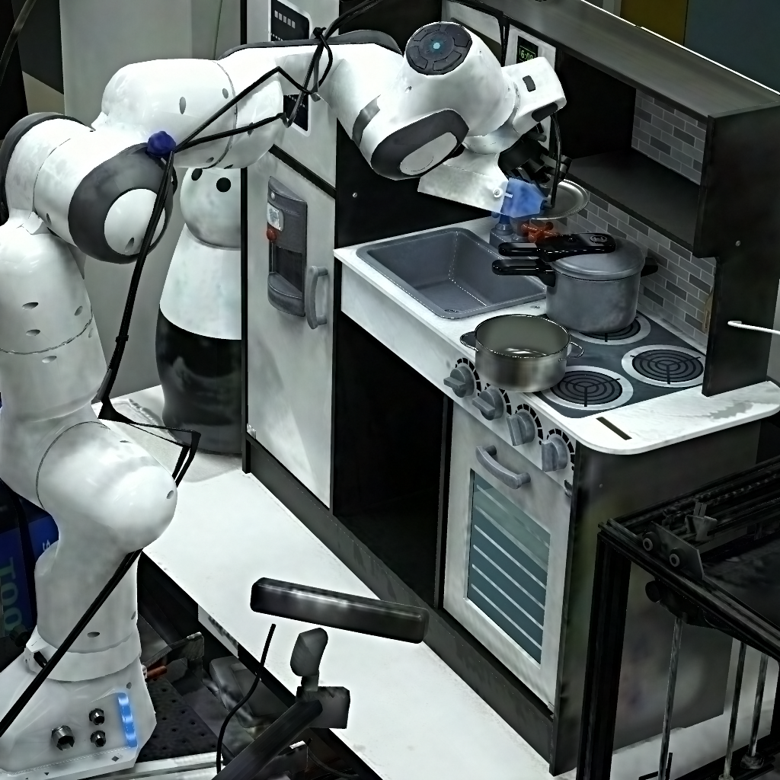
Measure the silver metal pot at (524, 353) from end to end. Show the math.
True span ≈ 12.8 cm
Edges: (478, 375), (565, 328)
Span in the image = √((565 - 478)² + (375 - 328)²) = 99 px
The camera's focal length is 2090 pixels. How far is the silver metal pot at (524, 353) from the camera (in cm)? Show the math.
Distance from the camera = focal length × true span / span in the image = 2090 × 12.8 / 99 = 270.2 cm
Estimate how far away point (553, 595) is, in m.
2.67
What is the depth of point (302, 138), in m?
2.99
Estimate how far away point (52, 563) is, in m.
2.23
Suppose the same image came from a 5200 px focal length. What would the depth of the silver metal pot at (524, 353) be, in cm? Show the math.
Distance from the camera = focal length × true span / span in the image = 5200 × 12.8 / 99 = 672.3 cm
